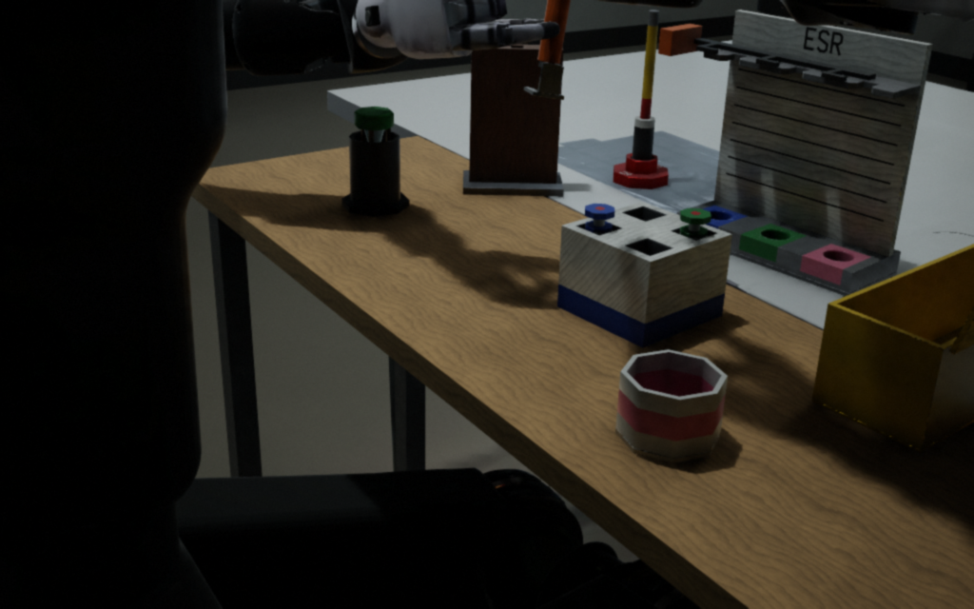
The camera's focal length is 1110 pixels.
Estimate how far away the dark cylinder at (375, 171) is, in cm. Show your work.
Physical size: about 6.9 cm
Edge pixels: (375, 142), (375, 216)
Size in the image = 216 - 142 = 74 px
Distance = focal length * physical size / size in the image = 1110 * 6.9 / 74 = 103.5 cm
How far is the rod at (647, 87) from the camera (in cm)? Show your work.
Physical size: about 15.0 cm
Edge pixels: (641, 160), (654, 9)
Size in the image = sqrt((654 - 641)^2 + (160 - 9)^2) = 152 px
Distance = focal length * physical size / size in the image = 1110 * 15.0 / 152 = 109.5 cm
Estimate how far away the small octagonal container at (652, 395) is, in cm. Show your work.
Physical size: about 6.3 cm
Edge pixels: (618, 399), (722, 413)
Size in the image = sqrt((722 - 618)^2 + (413 - 399)^2) = 105 px
Distance = focal length * physical size / size in the image = 1110 * 6.3 / 105 = 66.6 cm
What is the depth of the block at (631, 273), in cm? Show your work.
Physical size: about 12.6 cm
Edge pixels: (559, 264), (725, 285)
Size in the image = sqrt((725 - 559)^2 + (285 - 264)^2) = 167 px
Distance = focal length * physical size / size in the image = 1110 * 12.6 / 167 = 83.7 cm
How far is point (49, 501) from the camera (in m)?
0.617
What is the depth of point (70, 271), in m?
0.579
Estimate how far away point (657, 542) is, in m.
0.595
